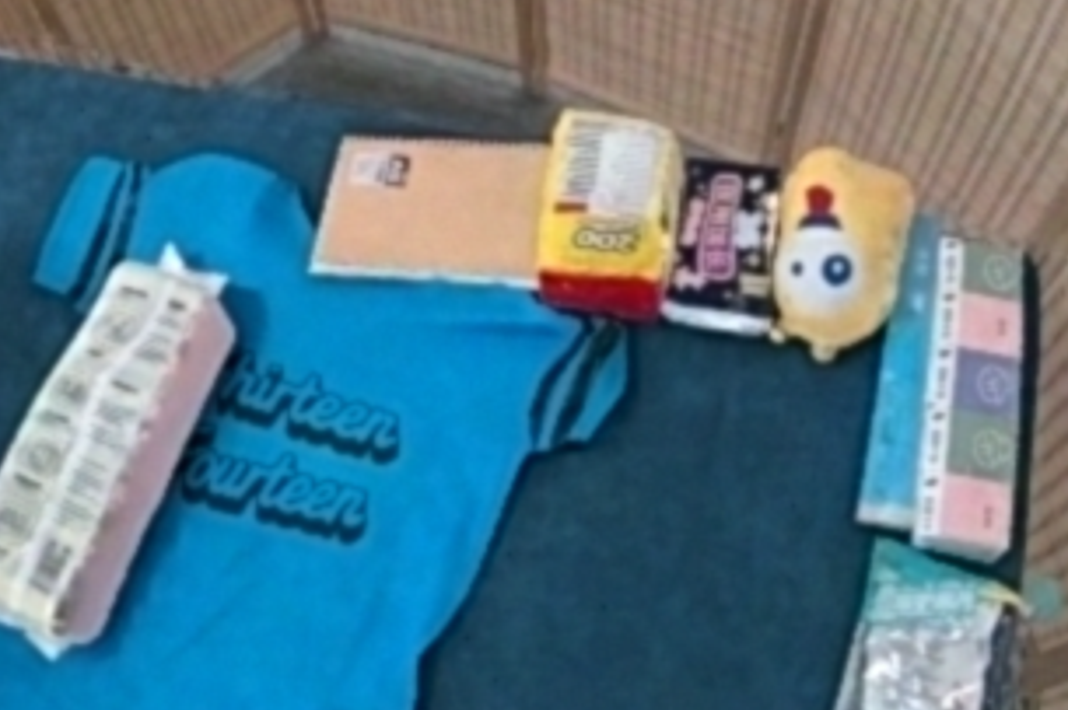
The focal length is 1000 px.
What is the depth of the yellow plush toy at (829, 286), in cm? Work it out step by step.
True size ≈ 16.7 cm
Edge pixels: (815, 356), (855, 157)
Apparent size = √((855 - 815)² + (356 - 157)²) = 203 px
Distance = focal length × true size / apparent size = 1000 × 16.7 / 203 = 82.3 cm
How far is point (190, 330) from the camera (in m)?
0.75
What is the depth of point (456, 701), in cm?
69.9
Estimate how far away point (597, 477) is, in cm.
78.6
